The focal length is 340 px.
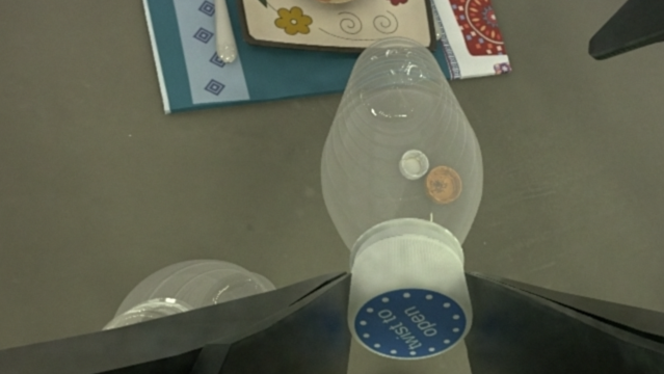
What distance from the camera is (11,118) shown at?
0.353 metres

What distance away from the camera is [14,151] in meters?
0.345

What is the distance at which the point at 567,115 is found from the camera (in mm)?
401

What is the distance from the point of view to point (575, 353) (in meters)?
0.030

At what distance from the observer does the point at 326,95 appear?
38.2 cm

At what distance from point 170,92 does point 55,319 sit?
21.4 centimetres

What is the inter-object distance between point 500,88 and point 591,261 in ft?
0.785

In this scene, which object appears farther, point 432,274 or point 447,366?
point 447,366

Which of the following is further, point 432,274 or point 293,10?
point 293,10

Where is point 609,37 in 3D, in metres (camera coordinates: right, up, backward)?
(0.148, 0.079, -0.159)

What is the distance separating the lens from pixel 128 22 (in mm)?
388

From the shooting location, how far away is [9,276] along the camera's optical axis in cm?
31.6

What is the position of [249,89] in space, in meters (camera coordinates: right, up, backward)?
(-0.074, 0.096, -0.372)

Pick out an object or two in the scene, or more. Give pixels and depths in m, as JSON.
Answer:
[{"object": "clear bottle", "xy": [420, 153], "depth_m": 0.099}, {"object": "bottle cap", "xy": [387, 291], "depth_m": 0.070}]

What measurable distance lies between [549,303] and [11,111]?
0.439m

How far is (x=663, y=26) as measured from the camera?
0.448 ft

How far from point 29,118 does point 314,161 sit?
244 millimetres
